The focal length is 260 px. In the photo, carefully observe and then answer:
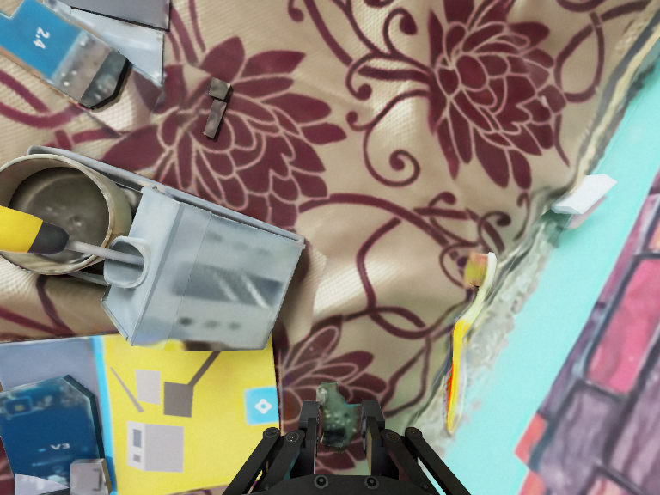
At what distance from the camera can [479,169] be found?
0.673ft

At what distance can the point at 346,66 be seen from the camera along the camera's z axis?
0.192 m

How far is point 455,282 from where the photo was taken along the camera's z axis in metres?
0.218

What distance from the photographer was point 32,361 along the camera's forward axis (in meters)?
0.175

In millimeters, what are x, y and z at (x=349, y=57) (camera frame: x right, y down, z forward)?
(14, -141, 191)

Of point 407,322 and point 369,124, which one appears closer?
point 369,124

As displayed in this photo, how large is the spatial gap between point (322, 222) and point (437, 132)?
0.112m

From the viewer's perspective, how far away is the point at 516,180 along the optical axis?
0.683ft

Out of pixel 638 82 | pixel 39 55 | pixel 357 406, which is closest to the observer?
pixel 357 406

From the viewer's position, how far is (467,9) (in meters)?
0.201

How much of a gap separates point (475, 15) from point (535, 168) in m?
0.129

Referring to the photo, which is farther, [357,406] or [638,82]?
[638,82]

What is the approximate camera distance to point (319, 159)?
0.196 metres

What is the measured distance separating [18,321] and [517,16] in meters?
0.422

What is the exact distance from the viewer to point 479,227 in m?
0.218

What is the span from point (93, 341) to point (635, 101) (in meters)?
0.502

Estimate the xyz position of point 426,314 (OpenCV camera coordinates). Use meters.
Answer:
(0.083, 0.058, 0.220)

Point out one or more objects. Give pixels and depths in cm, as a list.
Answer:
- yellow soldering iron (38, 233): 9.9 cm
- blue circuit board (28, 46): 16.0 cm
- small dark connector (218, 104): 18.0 cm
- grey rectangular sheet (145, 12): 16.9 cm
- small green circuit board (329, 398): 13.8 cm
- grey soldering iron stand (206, 248): 12.4 cm
